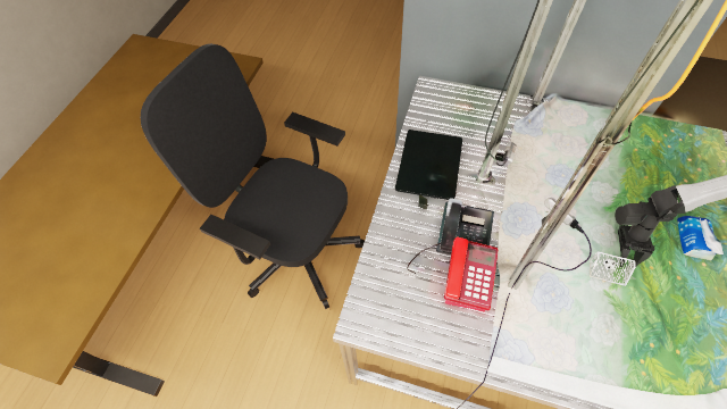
From where this photo was taken, how far away is the red phone at <456, 275>? -> 1.31 m.
does the blue tissue pack at <699, 241> sit further than 0.8 m away from the lens -> Yes.
Say the depth of point <178, 382>. -> 1.96 m.
0.9 m — is the black phone at <454, 207> closer than that to the camera? -> No.
Can you tell how far the black panel at <434, 174> is from the camera? -> 1.62 m.
In this picture, how far from the camera is point <347, 127>? -> 2.77 m.
Would the red telephone at <474, 289> be farther from the viewpoint than point <543, 209>? -> No.
